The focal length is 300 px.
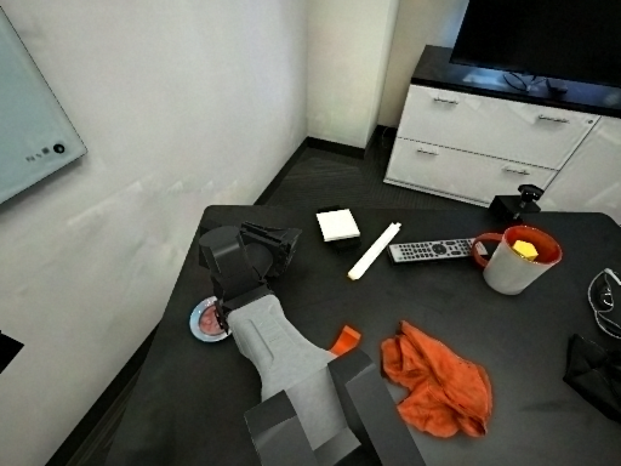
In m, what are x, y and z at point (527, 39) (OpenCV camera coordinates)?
(1.056, -0.944, 1.446)

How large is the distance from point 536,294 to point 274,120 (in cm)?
159.5

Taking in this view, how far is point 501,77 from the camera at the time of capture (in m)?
1.647

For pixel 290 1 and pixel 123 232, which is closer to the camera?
pixel 123 232

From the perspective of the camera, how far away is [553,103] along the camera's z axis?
4.828 feet

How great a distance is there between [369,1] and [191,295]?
1861 mm

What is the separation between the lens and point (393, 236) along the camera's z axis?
0.676m

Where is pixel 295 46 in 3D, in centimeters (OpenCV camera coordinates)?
(-9.1, -111.2, 177.1)

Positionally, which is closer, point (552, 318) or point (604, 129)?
point (552, 318)

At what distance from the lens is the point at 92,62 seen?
75.9 cm

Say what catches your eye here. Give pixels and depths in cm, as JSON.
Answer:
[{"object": "long white strip", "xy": [380, 245], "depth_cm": 65.2}, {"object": "glasses", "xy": [599, 299], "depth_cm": 56.7}, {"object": "white red mug", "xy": [507, 280], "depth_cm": 54.8}, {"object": "silver black remote", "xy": [450, 250], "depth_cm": 62.4}, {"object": "orange cloth", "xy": [467, 390], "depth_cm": 42.1}]

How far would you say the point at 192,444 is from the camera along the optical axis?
0.407 metres

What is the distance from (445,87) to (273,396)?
5.981 feet

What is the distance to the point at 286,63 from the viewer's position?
1732 millimetres

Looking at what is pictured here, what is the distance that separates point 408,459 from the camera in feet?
0.616

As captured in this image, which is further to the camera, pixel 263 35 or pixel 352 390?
pixel 263 35

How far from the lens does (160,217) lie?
113.7cm

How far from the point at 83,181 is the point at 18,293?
322 millimetres
